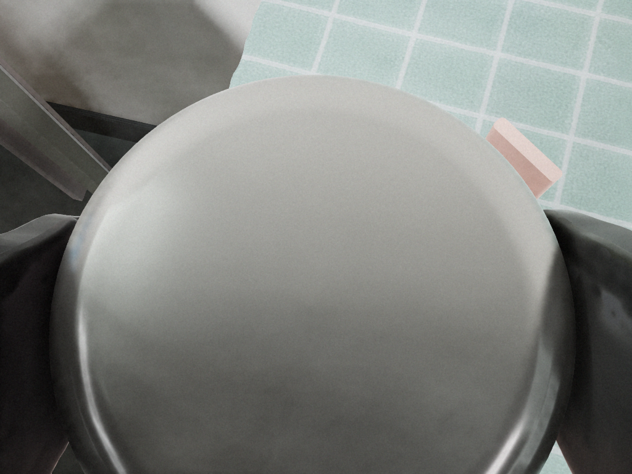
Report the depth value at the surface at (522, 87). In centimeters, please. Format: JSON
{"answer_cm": 33.3}

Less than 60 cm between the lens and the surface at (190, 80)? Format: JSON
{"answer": false}

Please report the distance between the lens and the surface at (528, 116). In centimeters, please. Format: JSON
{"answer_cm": 32.8}

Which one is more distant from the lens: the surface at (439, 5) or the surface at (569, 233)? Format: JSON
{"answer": "surface at (439, 5)"}

